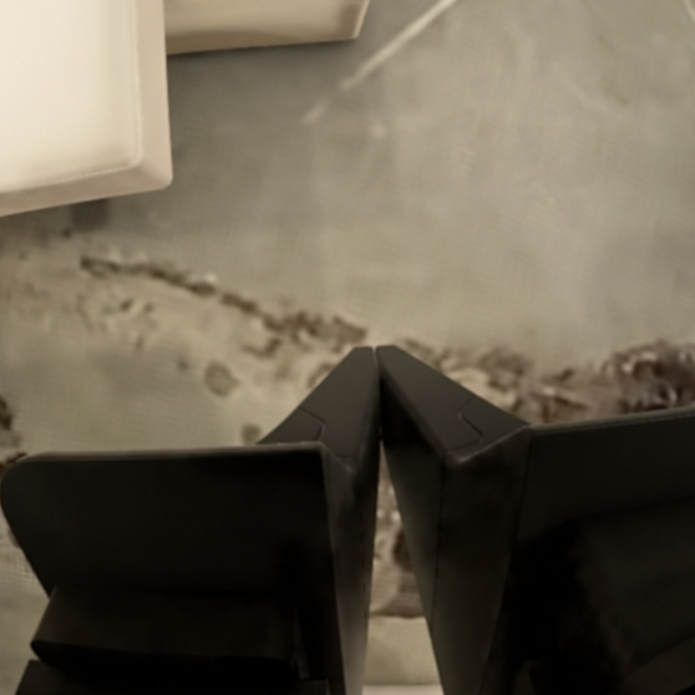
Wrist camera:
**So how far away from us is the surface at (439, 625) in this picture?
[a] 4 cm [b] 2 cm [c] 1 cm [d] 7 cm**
d

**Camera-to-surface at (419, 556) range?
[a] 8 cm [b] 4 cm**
a

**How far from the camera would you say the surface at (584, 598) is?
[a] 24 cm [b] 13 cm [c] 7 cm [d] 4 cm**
d

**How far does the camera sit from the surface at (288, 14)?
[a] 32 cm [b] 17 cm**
b

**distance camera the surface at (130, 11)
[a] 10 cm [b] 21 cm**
a

